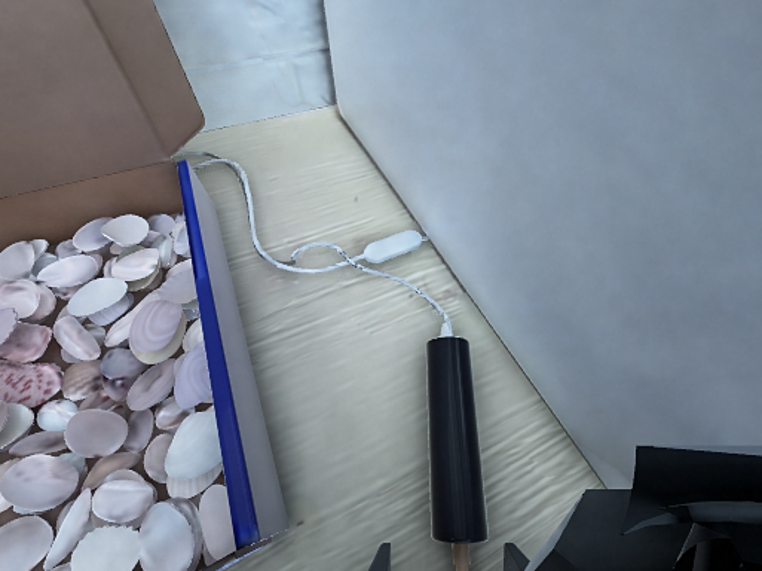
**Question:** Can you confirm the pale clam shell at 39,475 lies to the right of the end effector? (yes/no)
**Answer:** No.

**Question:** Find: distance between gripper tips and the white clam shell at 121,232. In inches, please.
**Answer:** 9.8

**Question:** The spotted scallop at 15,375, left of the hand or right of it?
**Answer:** left

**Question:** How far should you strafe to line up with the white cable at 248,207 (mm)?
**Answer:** 125 left

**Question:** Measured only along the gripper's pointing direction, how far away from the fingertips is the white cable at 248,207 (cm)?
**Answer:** 13.8

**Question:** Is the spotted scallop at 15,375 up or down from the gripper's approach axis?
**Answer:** up

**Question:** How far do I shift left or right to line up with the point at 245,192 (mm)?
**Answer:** 134 left

